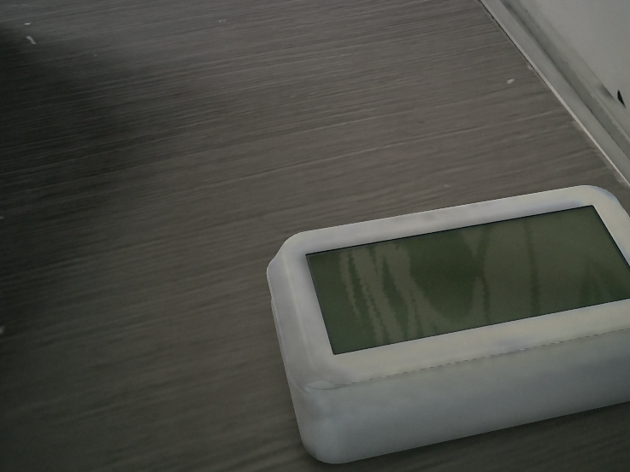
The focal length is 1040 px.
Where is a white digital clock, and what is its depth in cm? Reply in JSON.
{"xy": [376, 377], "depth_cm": 32.7}
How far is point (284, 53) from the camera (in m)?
0.548
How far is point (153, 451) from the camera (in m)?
0.360
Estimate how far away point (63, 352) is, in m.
0.393
